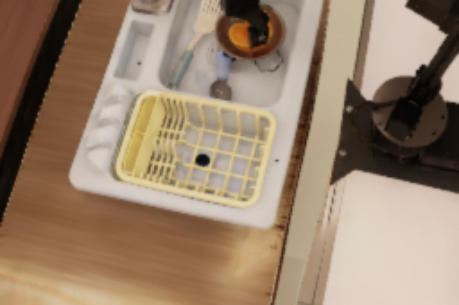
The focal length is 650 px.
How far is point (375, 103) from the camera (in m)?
0.829
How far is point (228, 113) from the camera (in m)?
0.840
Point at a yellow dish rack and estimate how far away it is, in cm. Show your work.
Location: (155, 112)
Endpoints: (125, 131), (268, 162)
Size in pixels = sqrt((268 - 125)^2 + (162 - 131)^2) = 146 px
Actual size: about 18.9 cm
Distance = focal length * actual size / size in pixels = 650 * 18.9 / 146 = 84.1 cm
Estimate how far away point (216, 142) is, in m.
0.871
